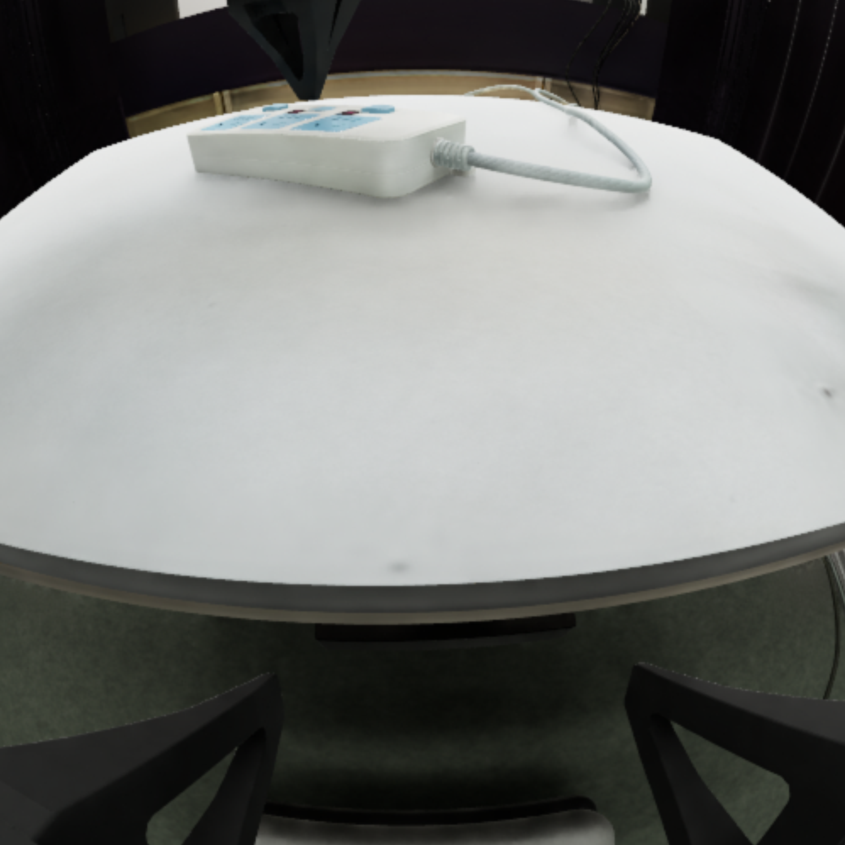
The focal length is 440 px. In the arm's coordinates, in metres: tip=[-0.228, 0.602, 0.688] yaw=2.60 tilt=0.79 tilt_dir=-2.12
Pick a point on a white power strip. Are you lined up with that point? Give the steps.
White power strip: at (309, 156)
Going straight down, the gripper lands at: (426, 726)
Offset right in the image: about -0.062 m
Offset up in the image: about 0.198 m
Image right, in the arm's axes = (cos(yaw), sin(yaw)) = (cos(2.60), sin(2.60)) = (-0.857, 0.516)
Image up, in the arm's axes = (-sin(yaw), cos(yaw)) = (-0.516, -0.857)
Move = offset right * image right + offset up * image up = -0.062 * (-0.857, 0.516) + 0.198 * (-0.516, -0.857) = (-0.049, -0.202) m
Target = tip + move = (-0.228, 0.602) + (-0.049, -0.202) = (-0.277, 0.400) m
Distance to move = sqrt((-0.049)^2 + (-0.202)^2) = 0.208 m
Lined up (within 0.02 m)? 0.208 >= 0.02, so no
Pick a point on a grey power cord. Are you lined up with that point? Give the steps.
Grey power cord: at (573, 180)
Going straight down, the gripper lands at: (426, 726)
Offset right in the image: about 0.056 m
Offset up in the image: about 0.180 m
Image right, in the arm's axes = (cos(yaw), sin(yaw)) = (cos(2.60), sin(2.60)) = (-0.857, 0.516)
Image up, in the arm's axes = (-sin(yaw), cos(yaw)) = (-0.516, -0.857)
Move = offset right * image right + offset up * image up = 0.056 * (-0.857, 0.516) + 0.180 * (-0.516, -0.857) = (-0.141, -0.125) m
Target = tip + move = (-0.228, 0.602) + (-0.141, -0.125) = (-0.369, 0.477) m
Distance to move = sqrt((-0.141)^2 + (-0.125)^2) = 0.188 m
Lined up (within 0.02 m)? 0.188 >= 0.02, so no
